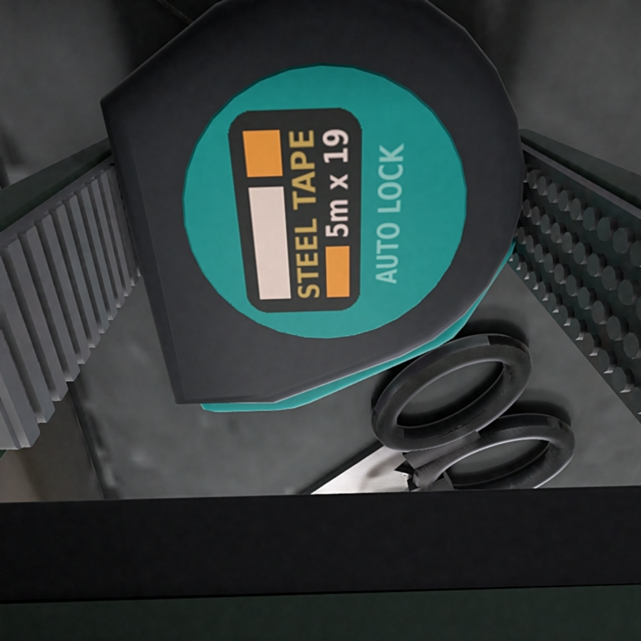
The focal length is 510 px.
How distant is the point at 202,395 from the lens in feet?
0.35

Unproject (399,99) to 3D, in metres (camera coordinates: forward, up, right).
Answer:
(0.078, 0.034, 0.012)

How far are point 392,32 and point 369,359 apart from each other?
0.06 meters

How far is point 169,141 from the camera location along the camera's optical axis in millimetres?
81

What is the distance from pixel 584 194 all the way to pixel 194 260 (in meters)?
0.06

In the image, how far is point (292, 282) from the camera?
9.4cm

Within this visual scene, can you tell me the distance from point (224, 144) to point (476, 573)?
7.4 cm

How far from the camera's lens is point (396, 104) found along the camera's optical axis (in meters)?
0.08

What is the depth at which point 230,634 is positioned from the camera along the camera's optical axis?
0.02 meters

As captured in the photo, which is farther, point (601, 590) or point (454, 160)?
point (454, 160)

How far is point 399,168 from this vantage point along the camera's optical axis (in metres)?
0.08

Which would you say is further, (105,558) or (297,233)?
(297,233)

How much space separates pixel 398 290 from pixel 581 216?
3.3cm

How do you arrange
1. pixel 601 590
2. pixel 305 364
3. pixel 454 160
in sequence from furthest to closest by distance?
pixel 305 364 > pixel 454 160 > pixel 601 590

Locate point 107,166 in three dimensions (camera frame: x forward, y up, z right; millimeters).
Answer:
(86, 26, -36)

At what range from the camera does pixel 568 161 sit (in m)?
0.08

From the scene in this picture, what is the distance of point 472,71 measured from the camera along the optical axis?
77mm
